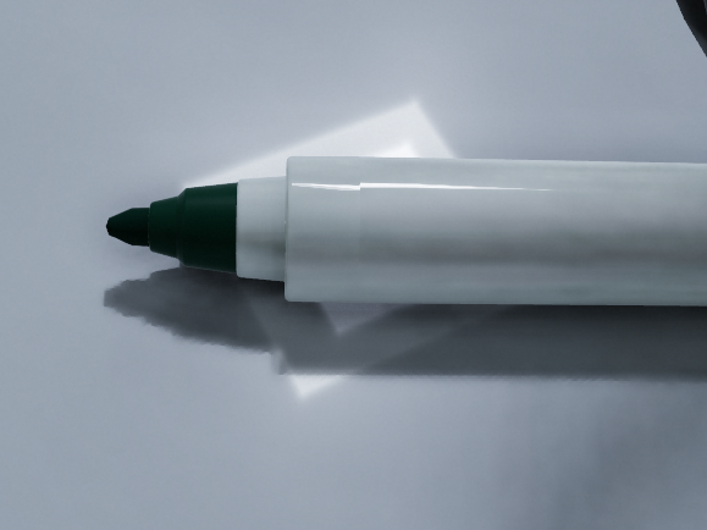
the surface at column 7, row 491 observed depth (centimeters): 20
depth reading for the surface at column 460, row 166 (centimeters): 21
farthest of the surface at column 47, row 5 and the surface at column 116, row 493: surface at column 47, row 5
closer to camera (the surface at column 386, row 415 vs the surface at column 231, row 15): surface at column 386, row 415
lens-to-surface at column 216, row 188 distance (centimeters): 21
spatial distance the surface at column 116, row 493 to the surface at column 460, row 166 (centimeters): 6
